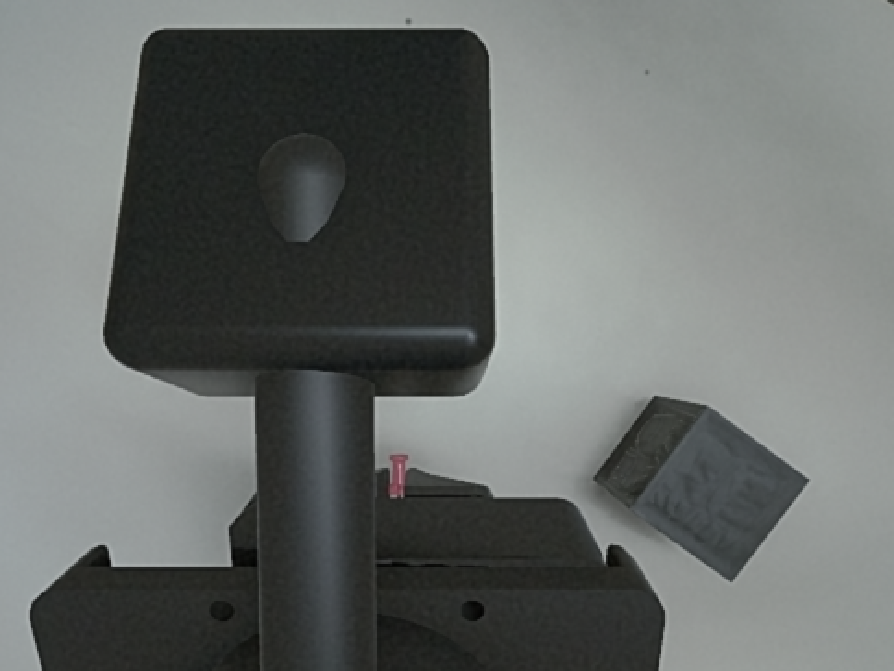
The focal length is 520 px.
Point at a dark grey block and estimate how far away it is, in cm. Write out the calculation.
Pixel: (704, 483)
Endpoints: (662, 532), (738, 428)
Size in pixels = √((738 − 662)² + (532 − 428)²) = 129 px
Actual size ≈ 5.3 cm
Depth = focal length × actual size / size in pixels = 520 × 5.3 / 129 = 21.4 cm
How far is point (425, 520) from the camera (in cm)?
10.3
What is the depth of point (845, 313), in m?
0.263
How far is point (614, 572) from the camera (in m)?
0.086
